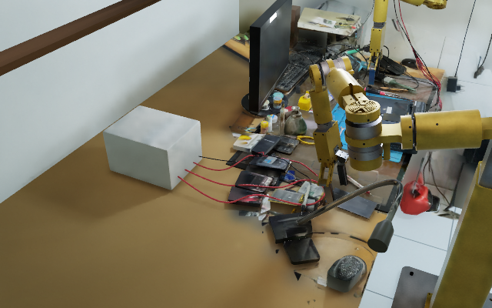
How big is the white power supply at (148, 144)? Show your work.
Actual span ≈ 32.2 cm
Edge pixels: (103, 133), (201, 159)
Apparent span = sqrt((201 - 103)^2 + (159 - 133)^2) = 101 px
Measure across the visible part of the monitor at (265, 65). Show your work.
Actual span ≈ 40.4 cm
Edge pixels: (264, 116), (268, 7)
Apparent span = sqrt((268 - 264)^2 + (116 - 7)^2) = 109 px
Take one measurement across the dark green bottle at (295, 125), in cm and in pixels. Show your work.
Actual span ≈ 7.9 cm
Edge pixels: (284, 125), (306, 126)
Apparent span = sqrt((306 - 284)^2 + (126 - 125)^2) = 22 px
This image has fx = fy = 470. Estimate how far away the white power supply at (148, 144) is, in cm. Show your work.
Depth = focal length * actual span / apparent span = 470 * 32.2 / 101 = 149.8 cm
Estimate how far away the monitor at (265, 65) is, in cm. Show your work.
Depth = focal length * actual span / apparent span = 470 * 40.4 / 109 = 174.2 cm
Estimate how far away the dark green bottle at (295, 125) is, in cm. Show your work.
Depth = focal length * actual span / apparent span = 470 * 7.9 / 22 = 168.8 cm
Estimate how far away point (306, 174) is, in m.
1.52
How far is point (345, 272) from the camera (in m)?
1.12
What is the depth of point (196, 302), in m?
1.12
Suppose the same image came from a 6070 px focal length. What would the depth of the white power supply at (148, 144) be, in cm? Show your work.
Depth = focal length * actual span / apparent span = 6070 * 32.2 / 101 = 1935.2 cm
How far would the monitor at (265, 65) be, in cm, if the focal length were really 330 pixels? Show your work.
Depth = focal length * actual span / apparent span = 330 * 40.4 / 109 = 122.3 cm
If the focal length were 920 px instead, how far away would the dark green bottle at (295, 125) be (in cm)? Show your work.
Depth = focal length * actual span / apparent span = 920 * 7.9 / 22 = 330.4 cm
